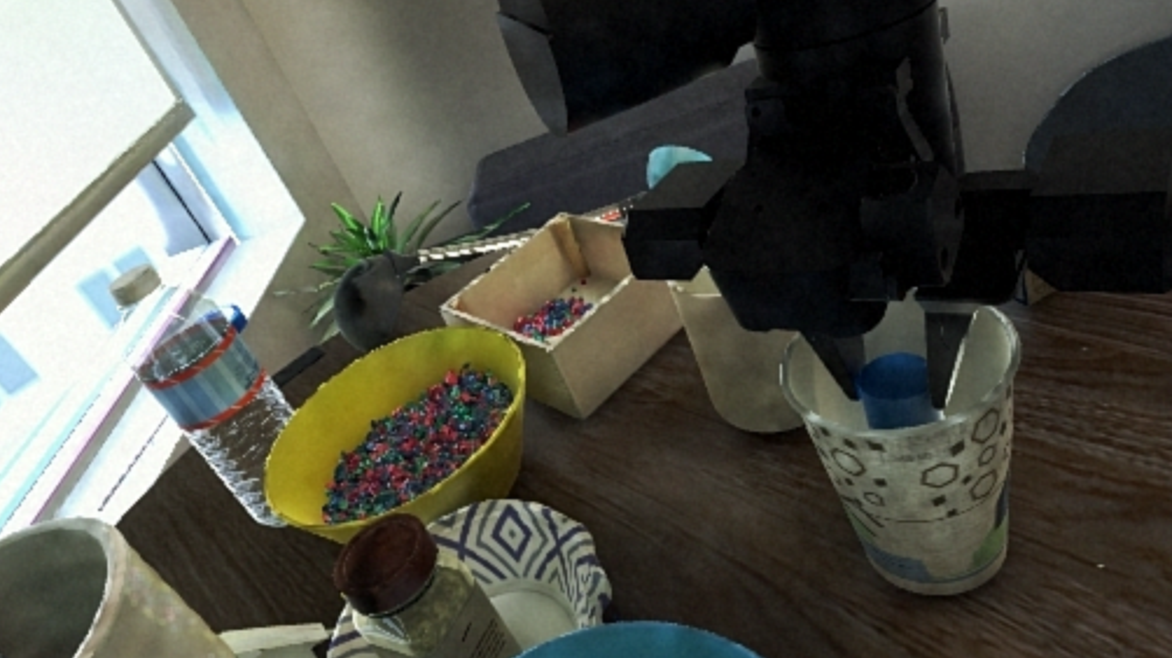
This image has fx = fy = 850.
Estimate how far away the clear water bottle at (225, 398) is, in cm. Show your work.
Real size ≈ 6.1 cm
Edge pixels: (182, 431), (263, 370)
Size in the image = sqrt((263 - 182)^2 + (431 - 370)^2) = 101 px
Distance = focal length * real size / size in the image = 850 * 6.1 / 101 = 51.3 cm
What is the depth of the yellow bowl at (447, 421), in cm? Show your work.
Real size ≈ 17.2 cm
Edge pixels: (264, 486), (524, 392)
Size in the image = sqrt((524 - 264)^2 + (486 - 392)^2) = 276 px
Distance = focal length * real size / size in the image = 850 * 17.2 / 276 = 53.0 cm
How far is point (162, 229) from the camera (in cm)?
170.9
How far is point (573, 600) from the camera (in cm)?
43.1
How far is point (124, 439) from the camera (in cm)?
122.3
